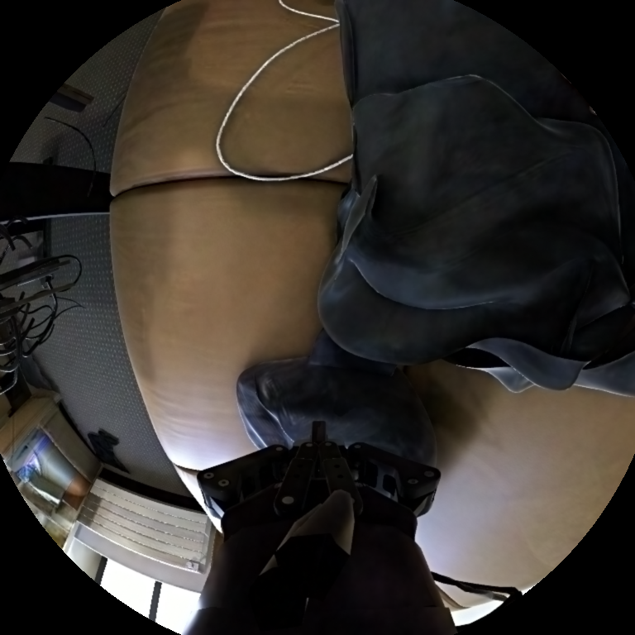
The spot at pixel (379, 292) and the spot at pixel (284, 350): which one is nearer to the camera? spot at pixel (379, 292)
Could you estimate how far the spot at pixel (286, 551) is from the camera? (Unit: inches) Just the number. 0.4
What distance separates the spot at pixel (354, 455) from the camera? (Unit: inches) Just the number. 4.8
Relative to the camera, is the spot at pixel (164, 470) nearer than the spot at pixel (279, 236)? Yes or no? No
